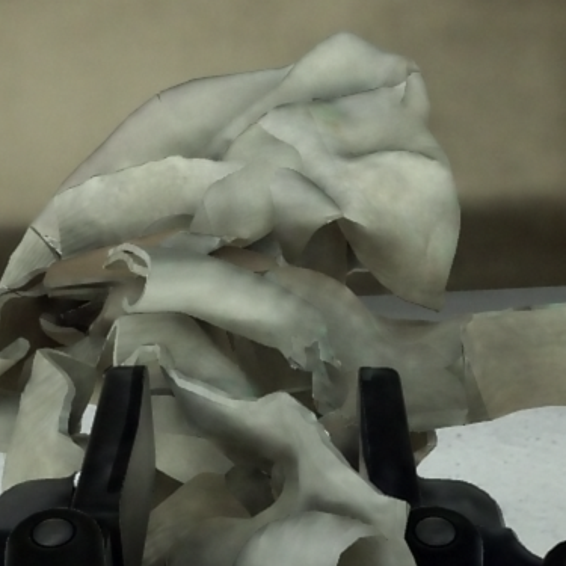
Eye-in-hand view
- Which is the more faraway one, the surface at (x=210, y=55) or the surface at (x=113, y=494)?
A. the surface at (x=113, y=494)
B. the surface at (x=210, y=55)
- B.
- When you look at this photo, can you tell me which of the two, the surface at (x=227, y=103) or the beige kitchen towel seen at (x=267, y=432), is positioned farther away from the camera that took it?
A. the beige kitchen towel seen at (x=267, y=432)
B. the surface at (x=227, y=103)
- B.
- Can you tell me whether the surface at (x=438, y=12) or the surface at (x=251, y=199) is closer to the camera?
A. the surface at (x=438, y=12)
B. the surface at (x=251, y=199)
- B.
- Between the beige kitchen towel seen at (x=267, y=432) and the surface at (x=210, y=55), how far is it?
A. 21.4 centimetres
B. 37.0 centimetres
- B.
